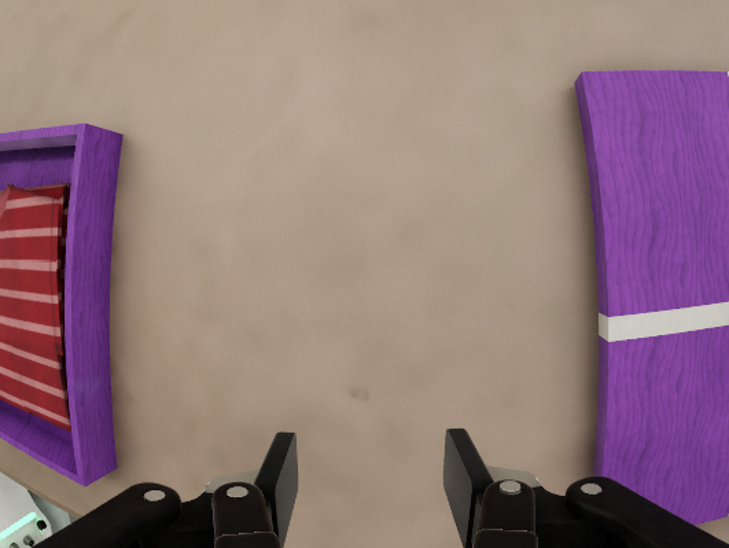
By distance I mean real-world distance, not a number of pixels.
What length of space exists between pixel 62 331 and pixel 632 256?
1.330ft

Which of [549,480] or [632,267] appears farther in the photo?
[549,480]

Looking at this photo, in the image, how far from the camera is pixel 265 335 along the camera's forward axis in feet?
0.974

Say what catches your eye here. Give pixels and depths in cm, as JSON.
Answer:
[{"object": "lid", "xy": [718, 327], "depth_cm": 21.5}]

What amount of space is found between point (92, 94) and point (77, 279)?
16.3 cm

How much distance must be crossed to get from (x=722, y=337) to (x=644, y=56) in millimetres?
182

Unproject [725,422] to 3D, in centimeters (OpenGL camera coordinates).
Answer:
(22.7, -9.8, -21.5)

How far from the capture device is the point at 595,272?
25.0cm

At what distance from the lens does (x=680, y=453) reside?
8.79 inches

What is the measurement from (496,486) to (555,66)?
24.8 cm

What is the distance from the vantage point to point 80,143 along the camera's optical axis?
274 millimetres

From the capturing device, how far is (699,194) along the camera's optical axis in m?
0.213

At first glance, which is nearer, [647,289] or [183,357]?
[647,289]

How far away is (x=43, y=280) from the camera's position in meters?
0.305

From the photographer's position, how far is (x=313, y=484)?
297 millimetres

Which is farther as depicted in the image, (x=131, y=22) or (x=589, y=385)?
(x=131, y=22)

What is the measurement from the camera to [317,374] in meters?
0.291

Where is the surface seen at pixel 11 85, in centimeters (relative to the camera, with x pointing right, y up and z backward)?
(-37.2, 19.0, -34.9)
